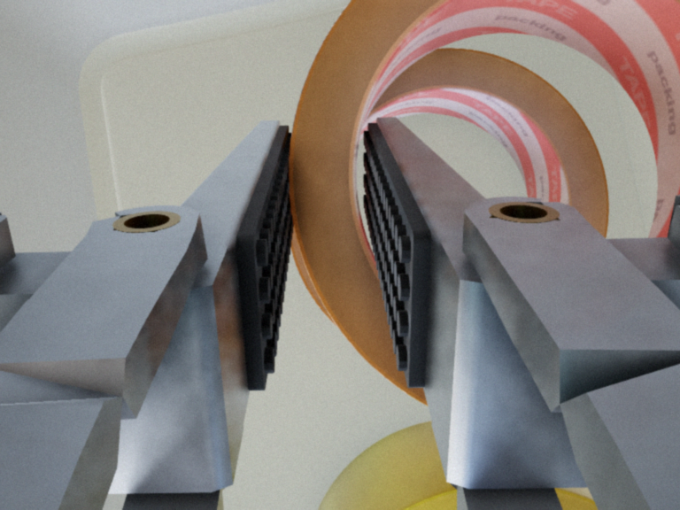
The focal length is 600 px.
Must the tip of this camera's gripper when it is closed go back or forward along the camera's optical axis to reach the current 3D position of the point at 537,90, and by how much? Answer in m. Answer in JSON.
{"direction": "forward", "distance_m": 0.055}

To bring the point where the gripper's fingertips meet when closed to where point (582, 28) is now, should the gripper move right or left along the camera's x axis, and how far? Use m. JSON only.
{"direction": "right", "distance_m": 0.056}

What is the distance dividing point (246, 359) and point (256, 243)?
14mm

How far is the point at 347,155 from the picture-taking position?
11.3 cm

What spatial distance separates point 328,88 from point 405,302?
0.05 meters

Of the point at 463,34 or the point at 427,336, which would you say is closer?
the point at 427,336

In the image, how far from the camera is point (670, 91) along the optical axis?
0.13m

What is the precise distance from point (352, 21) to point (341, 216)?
36mm

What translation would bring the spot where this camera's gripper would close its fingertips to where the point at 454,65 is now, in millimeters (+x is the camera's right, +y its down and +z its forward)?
(38, -40, 54)

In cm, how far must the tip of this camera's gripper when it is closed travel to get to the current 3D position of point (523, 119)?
8.6

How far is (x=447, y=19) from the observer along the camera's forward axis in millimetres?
123

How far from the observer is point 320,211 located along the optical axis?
4.44 inches

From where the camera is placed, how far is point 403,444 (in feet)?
0.69

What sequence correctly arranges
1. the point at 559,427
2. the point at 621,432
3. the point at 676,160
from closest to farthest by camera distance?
the point at 621,432 → the point at 559,427 → the point at 676,160

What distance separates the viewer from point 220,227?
66 mm

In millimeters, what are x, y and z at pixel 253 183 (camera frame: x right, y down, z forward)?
(-12, -10, 83)

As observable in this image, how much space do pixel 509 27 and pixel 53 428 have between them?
0.467 ft

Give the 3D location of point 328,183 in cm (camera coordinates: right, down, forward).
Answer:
(-0.2, -1.3, 11.3)

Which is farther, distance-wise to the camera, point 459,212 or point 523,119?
point 523,119

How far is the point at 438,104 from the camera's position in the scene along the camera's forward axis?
20.8 centimetres

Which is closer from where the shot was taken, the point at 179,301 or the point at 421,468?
the point at 179,301

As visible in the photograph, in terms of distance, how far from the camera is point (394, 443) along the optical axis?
0.22m

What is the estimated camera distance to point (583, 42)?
143 mm

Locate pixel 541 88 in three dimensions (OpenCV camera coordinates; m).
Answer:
(0.062, -0.052, 0.189)

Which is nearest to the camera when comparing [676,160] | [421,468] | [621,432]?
[621,432]

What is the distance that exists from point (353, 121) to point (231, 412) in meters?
0.07
